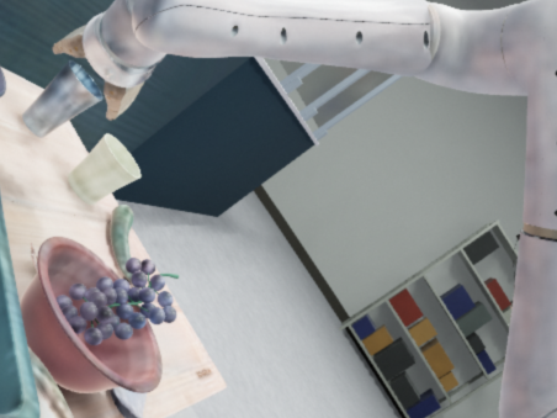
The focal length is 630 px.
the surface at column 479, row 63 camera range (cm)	66
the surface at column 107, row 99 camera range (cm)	76
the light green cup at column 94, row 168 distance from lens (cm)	84
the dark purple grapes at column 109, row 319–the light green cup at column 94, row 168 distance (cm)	35
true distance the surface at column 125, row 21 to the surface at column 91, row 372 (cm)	34
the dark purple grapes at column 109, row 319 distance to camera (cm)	54
